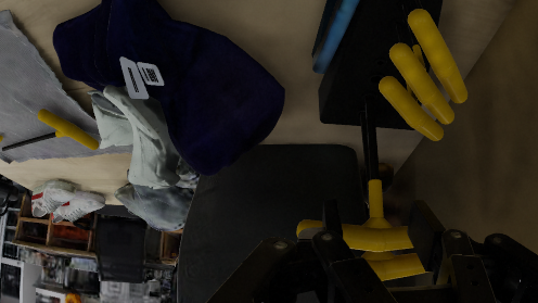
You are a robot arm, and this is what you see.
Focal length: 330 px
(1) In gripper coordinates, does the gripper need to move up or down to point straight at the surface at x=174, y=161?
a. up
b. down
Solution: b.
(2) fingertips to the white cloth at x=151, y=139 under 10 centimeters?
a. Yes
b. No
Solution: b.
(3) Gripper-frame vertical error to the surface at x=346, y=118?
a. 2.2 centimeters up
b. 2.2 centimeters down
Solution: a.
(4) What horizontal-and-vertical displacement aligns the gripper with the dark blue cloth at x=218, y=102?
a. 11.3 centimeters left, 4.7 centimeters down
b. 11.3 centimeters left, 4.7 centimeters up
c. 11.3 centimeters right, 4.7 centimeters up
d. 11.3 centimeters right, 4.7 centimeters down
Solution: b.
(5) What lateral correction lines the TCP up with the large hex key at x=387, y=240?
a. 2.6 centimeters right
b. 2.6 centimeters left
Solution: a.
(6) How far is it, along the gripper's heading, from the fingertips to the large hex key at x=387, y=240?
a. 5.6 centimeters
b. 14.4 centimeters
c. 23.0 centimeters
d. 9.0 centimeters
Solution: a.
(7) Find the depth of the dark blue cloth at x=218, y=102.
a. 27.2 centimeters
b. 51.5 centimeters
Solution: a.
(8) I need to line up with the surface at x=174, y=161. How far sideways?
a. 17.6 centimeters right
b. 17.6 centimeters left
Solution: b.
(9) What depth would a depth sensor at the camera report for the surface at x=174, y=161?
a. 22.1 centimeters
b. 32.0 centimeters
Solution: b.
